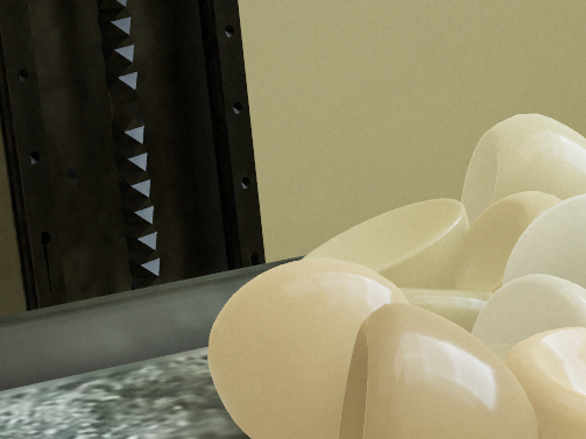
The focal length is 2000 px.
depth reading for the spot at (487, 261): 45.1cm
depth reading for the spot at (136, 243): 101.1cm
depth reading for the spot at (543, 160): 46.4cm
